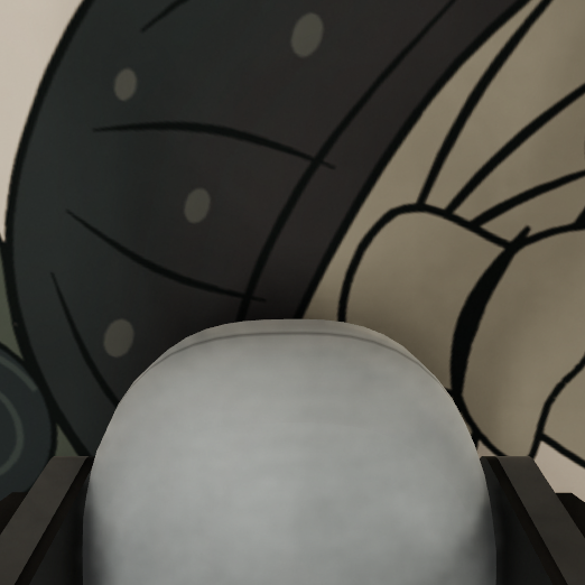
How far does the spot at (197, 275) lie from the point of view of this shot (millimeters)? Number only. 124
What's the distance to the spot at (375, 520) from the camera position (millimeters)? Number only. 79
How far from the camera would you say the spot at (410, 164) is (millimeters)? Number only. 115
